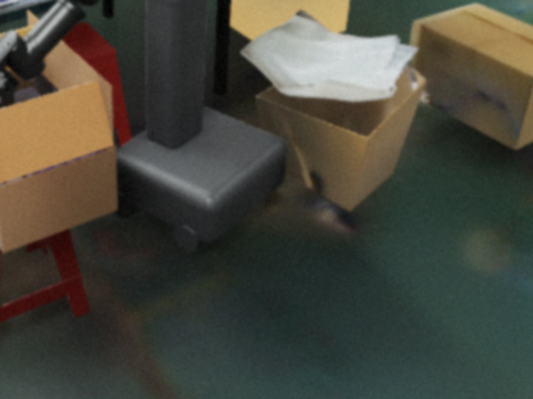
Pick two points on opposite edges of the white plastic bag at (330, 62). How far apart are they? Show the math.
Physical size ≈ 54.9 cm
Edge pixels: (253, 41), (396, 80)
Size in the image = √((396 − 253)² + (80 − 41)²) = 148 px
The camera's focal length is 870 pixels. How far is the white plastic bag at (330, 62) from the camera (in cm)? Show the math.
Depth = focal length × physical size / size in the image = 870 × 54.9 / 148 = 322.7 cm
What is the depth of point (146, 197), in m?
2.907
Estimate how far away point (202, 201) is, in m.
2.750
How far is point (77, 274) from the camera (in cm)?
256.8
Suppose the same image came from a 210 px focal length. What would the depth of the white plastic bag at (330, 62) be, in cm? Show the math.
Depth = focal length × physical size / size in the image = 210 × 54.9 / 148 = 77.9 cm
